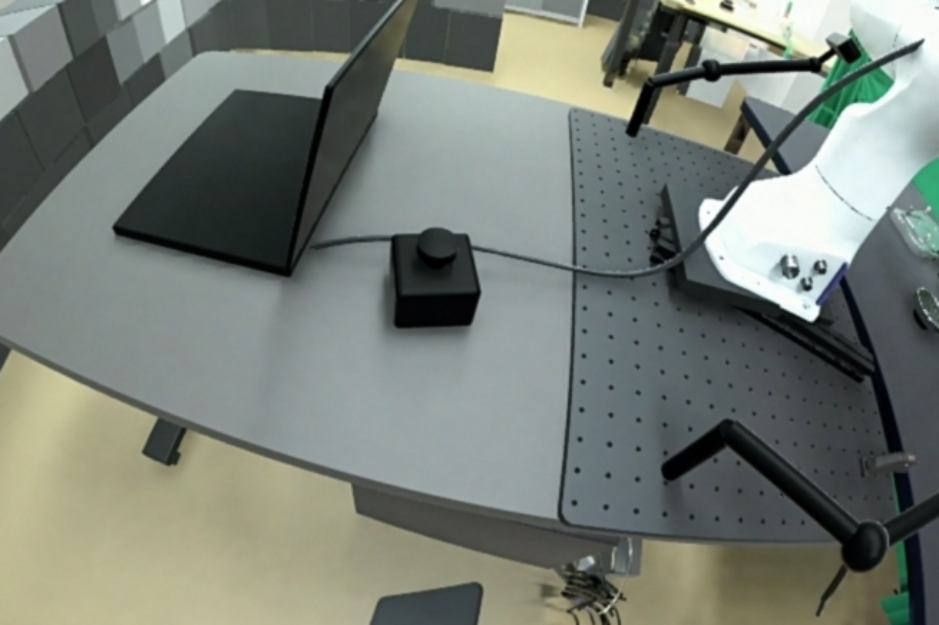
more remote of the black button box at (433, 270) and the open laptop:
The open laptop
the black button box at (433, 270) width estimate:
8.2 cm
